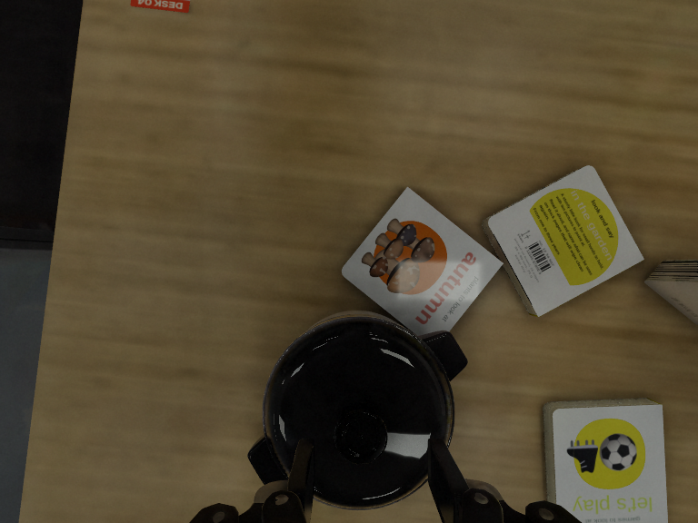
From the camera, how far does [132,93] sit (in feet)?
0.885

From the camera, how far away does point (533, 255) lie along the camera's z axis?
256 mm

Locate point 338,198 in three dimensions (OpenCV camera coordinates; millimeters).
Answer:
(-9, -54, 269)

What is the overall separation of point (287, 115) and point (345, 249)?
4.92 inches

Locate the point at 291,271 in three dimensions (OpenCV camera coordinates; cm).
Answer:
(-4.9, 0.8, 26.8)

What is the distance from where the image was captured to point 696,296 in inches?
9.41

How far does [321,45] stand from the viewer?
271mm

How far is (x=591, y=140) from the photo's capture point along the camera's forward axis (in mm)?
271

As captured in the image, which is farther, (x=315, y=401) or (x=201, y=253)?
(x=201, y=253)

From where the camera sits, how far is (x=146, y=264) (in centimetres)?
26.8

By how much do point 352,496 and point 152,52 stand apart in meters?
0.375

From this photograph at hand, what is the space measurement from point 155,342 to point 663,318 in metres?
0.433

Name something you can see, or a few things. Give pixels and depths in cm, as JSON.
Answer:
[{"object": "flat white book", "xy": [437, 283], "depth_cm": 25.6}]

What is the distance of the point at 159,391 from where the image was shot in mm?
266

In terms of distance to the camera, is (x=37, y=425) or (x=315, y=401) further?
(x=37, y=425)

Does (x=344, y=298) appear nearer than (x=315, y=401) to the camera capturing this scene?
No

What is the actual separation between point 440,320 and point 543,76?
22.8cm

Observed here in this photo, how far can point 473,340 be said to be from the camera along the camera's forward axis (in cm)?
26.8
